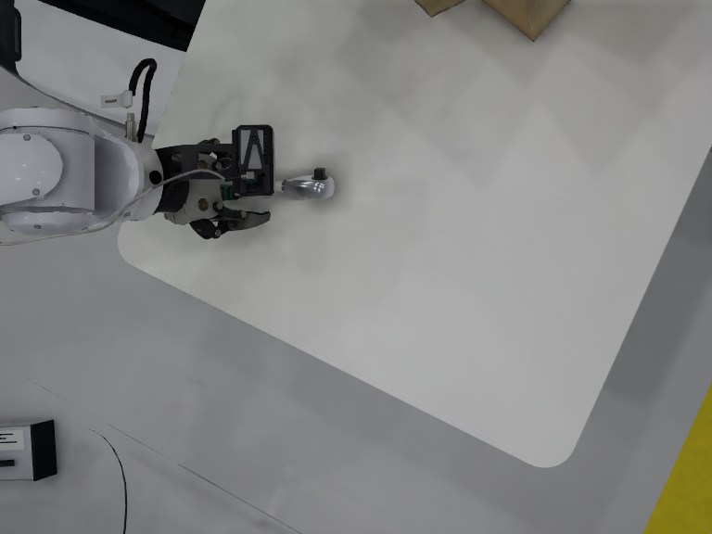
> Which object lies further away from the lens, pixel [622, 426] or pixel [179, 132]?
Pixel [622, 426]
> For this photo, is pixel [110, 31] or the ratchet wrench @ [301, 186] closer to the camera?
The ratchet wrench @ [301, 186]
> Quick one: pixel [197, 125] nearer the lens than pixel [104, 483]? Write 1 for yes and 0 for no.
1
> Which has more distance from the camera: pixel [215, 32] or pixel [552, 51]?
Pixel [215, 32]
